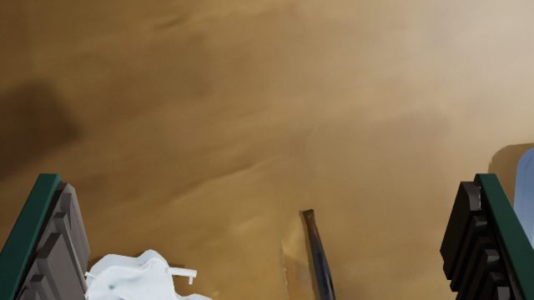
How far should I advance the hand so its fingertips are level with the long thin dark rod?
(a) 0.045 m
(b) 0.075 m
(b)

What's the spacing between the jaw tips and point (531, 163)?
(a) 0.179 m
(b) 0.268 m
(a)

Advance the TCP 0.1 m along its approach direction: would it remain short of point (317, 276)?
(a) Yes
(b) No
(b)

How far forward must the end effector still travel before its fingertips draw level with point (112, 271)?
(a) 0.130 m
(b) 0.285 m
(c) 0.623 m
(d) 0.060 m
(d)

